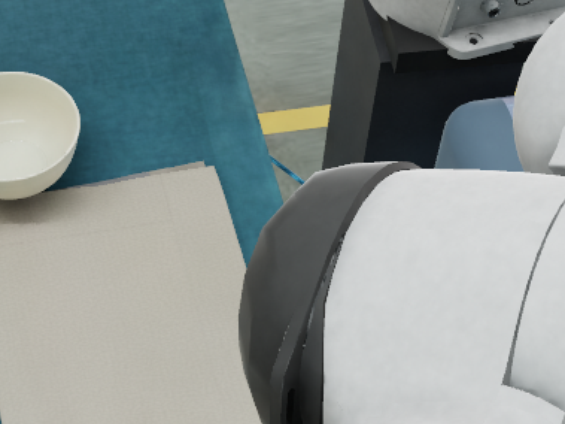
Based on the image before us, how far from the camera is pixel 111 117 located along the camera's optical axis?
3.830 ft

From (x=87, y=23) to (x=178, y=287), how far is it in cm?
30.8

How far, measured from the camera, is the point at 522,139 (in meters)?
0.47

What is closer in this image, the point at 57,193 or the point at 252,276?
the point at 252,276

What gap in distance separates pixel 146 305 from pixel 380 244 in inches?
25.73

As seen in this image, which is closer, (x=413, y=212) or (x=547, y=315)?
(x=547, y=315)

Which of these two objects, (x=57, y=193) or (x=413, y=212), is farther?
(x=57, y=193)

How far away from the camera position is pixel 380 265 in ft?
1.34

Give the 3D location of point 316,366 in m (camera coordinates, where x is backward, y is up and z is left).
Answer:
(-0.404, -0.047, -0.010)

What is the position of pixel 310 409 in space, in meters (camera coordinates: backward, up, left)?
(-0.406, -0.060, -0.009)

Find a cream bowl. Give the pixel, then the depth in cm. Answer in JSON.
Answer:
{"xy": [9, 136], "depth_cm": 113.7}

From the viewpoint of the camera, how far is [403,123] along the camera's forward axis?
130.5 centimetres

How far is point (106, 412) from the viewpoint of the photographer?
98.8cm

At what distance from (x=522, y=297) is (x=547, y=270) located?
0.01 metres

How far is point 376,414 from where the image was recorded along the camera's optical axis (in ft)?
1.27

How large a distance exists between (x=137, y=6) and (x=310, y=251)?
86.7 cm

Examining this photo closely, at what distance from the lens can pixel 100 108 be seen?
1173 millimetres

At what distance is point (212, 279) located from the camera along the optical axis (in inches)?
41.98
